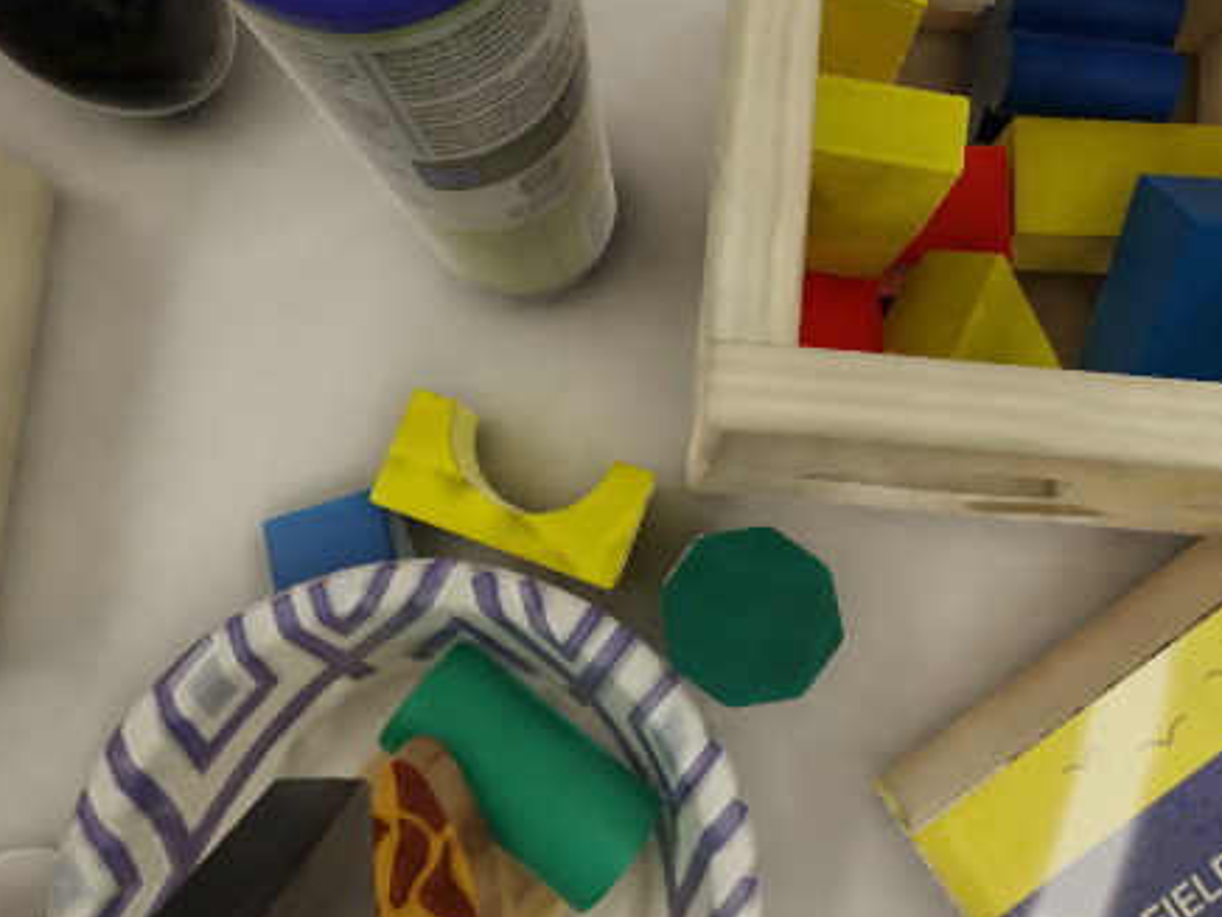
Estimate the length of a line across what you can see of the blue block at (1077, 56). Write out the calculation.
Real size ≈ 5.1 cm
Endpoints: (970, 52), (1182, 60)
Size in pixels = √((1182 - 970)² + (60 - 52)²) = 212 px
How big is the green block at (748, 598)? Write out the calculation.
Real size ≈ 3.8 cm
Endpoints: (738, 527), (763, 703)
Size in pixels = √((763 - 738)² + (703 - 527)²) = 178 px
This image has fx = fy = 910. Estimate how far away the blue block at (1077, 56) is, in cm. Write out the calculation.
Depth = focal length · real size / size in pixels = 910 · 5.1 / 212 = 21.9 cm
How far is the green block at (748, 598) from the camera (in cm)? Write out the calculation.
Depth = focal length · real size / size in pixels = 910 · 3.8 / 178 = 19.4 cm
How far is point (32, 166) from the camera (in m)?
0.248
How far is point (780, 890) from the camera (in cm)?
23.2
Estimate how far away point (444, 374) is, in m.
0.245
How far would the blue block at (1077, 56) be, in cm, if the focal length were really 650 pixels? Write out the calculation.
Depth = focal length · real size / size in pixels = 650 · 5.1 / 212 = 15.6 cm
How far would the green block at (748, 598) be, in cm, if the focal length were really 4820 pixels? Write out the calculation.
Depth = focal length · real size / size in pixels = 4820 · 3.8 / 178 = 102.9 cm
